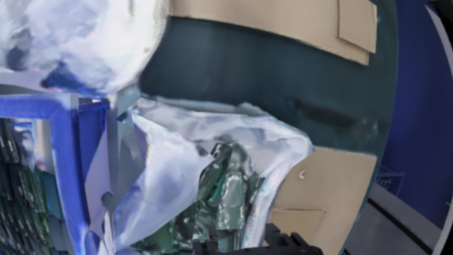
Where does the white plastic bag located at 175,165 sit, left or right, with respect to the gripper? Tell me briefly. From what I can see, left.
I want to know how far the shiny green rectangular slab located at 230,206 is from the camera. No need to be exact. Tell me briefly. Roughly 25cm from the viewpoint.
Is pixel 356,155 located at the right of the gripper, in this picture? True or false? True.
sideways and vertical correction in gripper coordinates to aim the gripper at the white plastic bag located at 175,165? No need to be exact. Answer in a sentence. It's 6cm to the left and 6cm up in the gripper's frame.
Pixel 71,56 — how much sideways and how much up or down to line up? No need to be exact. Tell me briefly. Approximately 19cm to the left and 19cm up.
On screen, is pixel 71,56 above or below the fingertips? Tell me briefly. In the 2D image, pixel 71,56 is above the fingertips.
